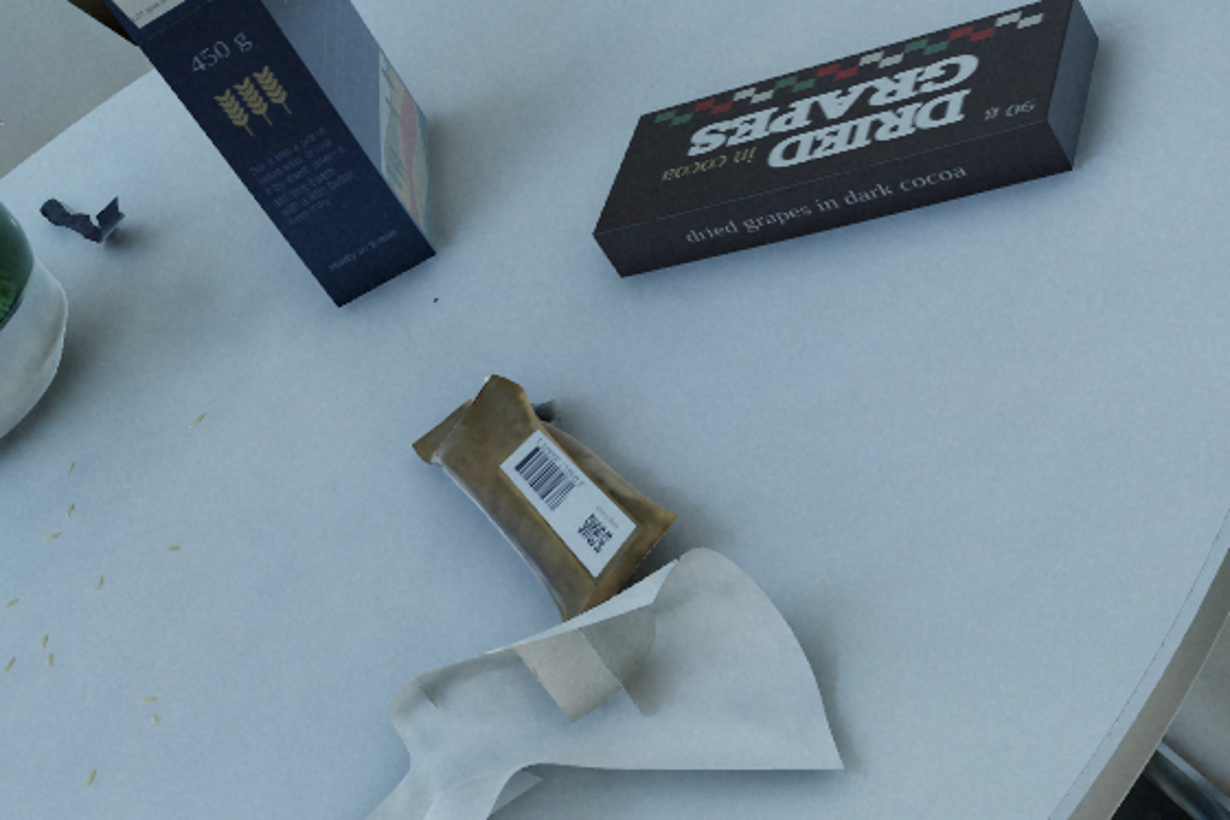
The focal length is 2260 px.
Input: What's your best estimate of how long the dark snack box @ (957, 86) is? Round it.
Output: Probably 16 cm.
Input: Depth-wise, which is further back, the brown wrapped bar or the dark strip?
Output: It would be the dark strip.
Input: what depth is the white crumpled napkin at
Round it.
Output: It's 56 cm away.
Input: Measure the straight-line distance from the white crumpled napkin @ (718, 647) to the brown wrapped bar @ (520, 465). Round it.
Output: The distance is about 11 cm.
